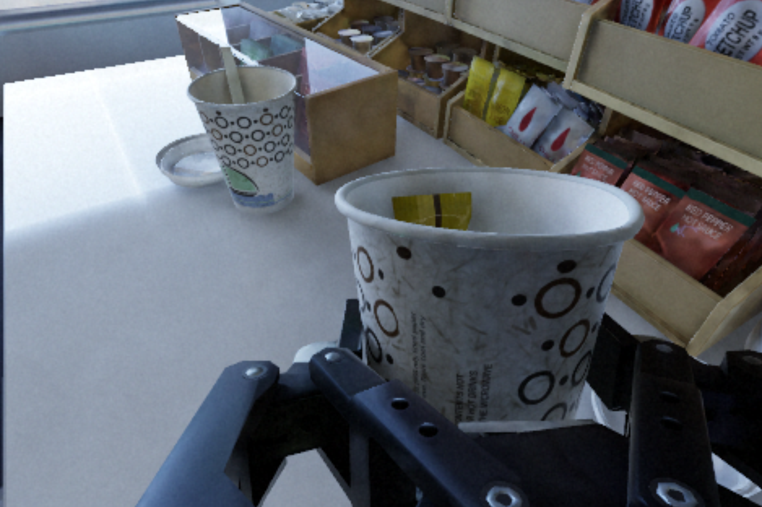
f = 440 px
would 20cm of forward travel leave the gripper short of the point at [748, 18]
No.
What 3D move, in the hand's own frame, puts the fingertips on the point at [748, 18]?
Right: 17.0cm, up: 12.3cm and forward: 10.1cm.
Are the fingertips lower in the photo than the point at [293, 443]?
No.
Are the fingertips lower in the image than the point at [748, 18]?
Yes.
